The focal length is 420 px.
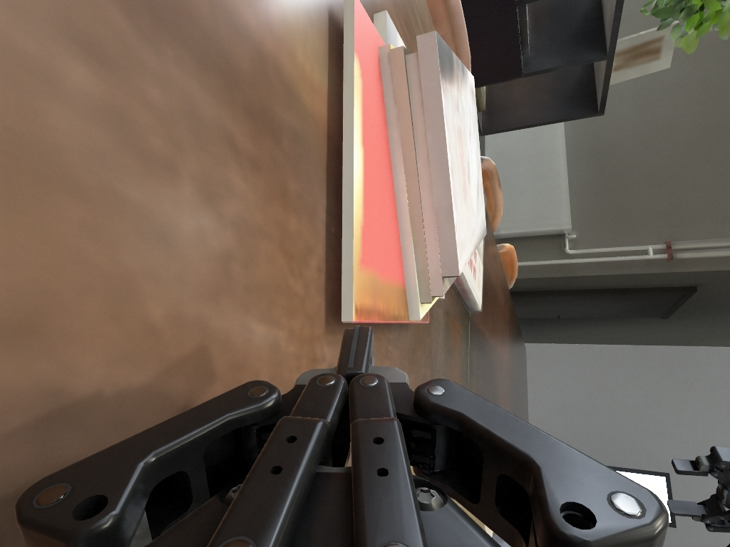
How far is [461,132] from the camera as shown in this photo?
441mm

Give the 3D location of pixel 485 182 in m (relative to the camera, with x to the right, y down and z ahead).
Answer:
(0.364, -0.276, 1.262)

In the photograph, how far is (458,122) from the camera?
0.428m

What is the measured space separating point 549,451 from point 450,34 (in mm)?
867

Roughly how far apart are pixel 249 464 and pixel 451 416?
58mm

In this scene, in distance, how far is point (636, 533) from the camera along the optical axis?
7.1 centimetres

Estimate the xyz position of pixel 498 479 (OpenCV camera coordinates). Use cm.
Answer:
(3.1, 4.8, 9.6)

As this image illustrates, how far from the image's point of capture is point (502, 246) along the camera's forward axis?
1.620 m

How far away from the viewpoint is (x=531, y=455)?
0.290 feet

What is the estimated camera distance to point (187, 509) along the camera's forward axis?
4.00 inches

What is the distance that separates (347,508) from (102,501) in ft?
0.160

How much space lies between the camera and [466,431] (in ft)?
0.330

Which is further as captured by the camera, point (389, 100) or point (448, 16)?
point (448, 16)

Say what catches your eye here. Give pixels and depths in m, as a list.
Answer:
- red book (366,285): 0.323 m
- thin book (398,182): 0.392 m

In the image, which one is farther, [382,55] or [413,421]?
[382,55]

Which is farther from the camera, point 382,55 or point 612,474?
point 382,55

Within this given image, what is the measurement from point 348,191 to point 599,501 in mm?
262

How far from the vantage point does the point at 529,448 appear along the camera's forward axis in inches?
3.56
